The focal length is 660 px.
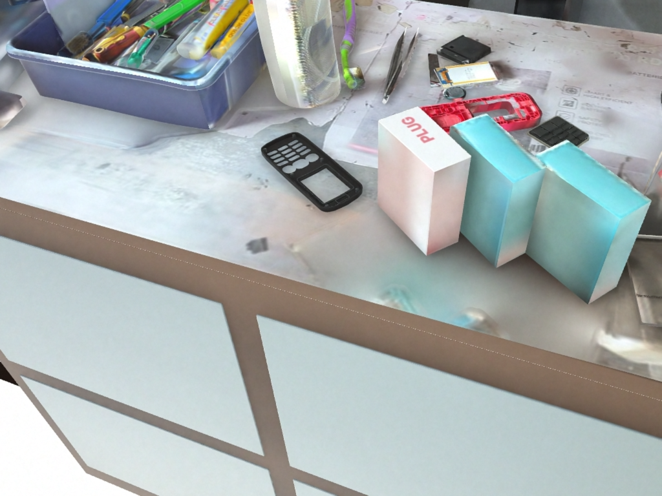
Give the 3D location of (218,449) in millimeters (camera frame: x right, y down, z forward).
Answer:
(-150, 268, 872)

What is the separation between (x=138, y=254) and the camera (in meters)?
0.59

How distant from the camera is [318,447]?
0.73 metres

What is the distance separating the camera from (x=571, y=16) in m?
1.45

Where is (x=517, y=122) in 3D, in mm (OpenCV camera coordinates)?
(177, -119, 622)

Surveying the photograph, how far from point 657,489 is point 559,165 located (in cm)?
28.5

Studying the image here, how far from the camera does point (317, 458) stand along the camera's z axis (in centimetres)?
75.9

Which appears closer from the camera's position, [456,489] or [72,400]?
[456,489]

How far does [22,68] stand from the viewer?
0.75 meters

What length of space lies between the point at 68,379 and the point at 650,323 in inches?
29.13

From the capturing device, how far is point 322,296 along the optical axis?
522 millimetres

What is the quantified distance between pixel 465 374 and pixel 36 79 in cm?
52.4

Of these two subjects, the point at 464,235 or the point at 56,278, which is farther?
the point at 56,278

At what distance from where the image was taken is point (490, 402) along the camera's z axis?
1.762 feet

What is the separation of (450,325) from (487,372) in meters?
0.06

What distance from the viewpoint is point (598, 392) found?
1.566 ft

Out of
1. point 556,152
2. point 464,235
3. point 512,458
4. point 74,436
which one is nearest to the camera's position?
point 556,152
